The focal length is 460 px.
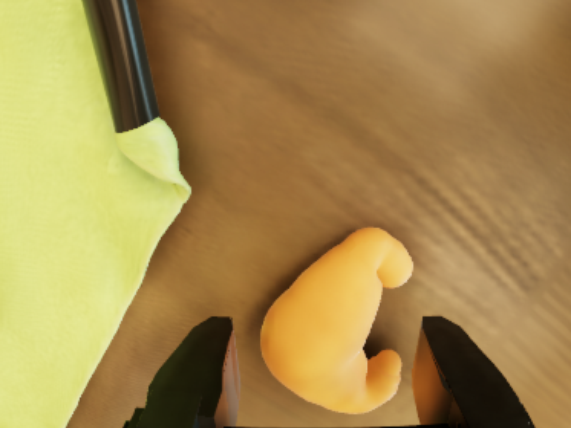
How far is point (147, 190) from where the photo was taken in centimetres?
13.2

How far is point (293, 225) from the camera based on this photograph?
0.139 meters

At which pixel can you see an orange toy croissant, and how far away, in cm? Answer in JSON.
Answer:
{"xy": [311, 349], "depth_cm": 12.2}

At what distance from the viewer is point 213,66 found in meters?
0.125

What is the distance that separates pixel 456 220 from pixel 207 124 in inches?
3.17

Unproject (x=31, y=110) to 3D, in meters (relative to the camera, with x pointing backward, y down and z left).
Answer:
(-0.128, -0.035, 0.080)

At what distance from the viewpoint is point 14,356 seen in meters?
0.160

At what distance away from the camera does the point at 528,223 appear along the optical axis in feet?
0.439

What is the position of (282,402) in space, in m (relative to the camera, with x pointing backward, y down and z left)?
(-0.161, 0.071, 0.002)

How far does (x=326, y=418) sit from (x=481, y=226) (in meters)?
0.092

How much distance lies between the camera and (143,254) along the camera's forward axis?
0.138 meters

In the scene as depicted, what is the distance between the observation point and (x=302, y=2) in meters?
0.118

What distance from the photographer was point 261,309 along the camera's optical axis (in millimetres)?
149

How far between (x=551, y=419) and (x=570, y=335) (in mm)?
45

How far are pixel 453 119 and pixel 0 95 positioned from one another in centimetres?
14.1
